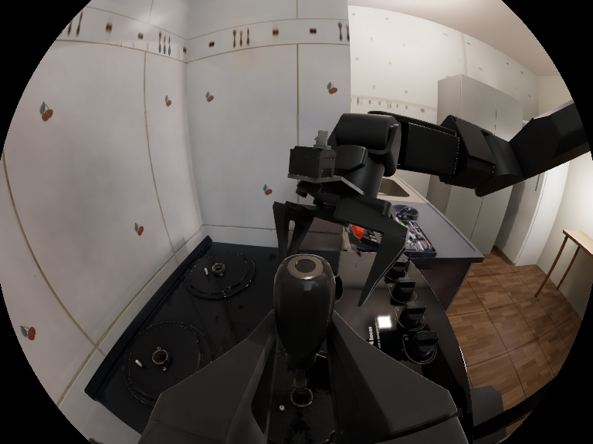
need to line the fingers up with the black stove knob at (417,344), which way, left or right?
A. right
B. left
A

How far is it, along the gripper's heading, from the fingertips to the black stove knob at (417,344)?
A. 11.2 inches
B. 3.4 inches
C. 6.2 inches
B

